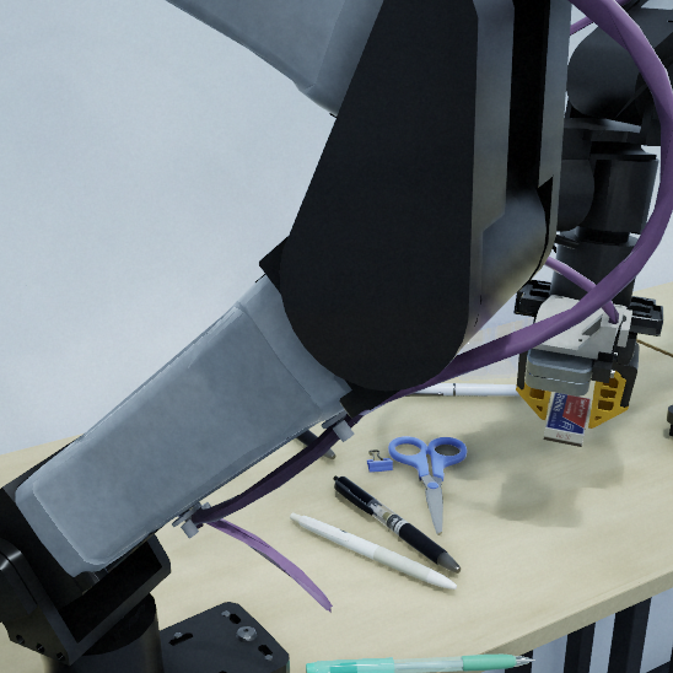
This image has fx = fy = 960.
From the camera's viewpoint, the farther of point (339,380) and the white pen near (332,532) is the white pen near (332,532).
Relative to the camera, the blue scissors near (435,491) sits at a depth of 29 inches.
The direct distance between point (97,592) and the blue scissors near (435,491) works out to 13 inches.
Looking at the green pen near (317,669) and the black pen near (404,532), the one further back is the black pen.
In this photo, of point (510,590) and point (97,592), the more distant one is point (510,590).
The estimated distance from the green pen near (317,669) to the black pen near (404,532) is 6 inches.
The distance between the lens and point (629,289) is 27 inches.
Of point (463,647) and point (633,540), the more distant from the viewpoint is point (633,540).
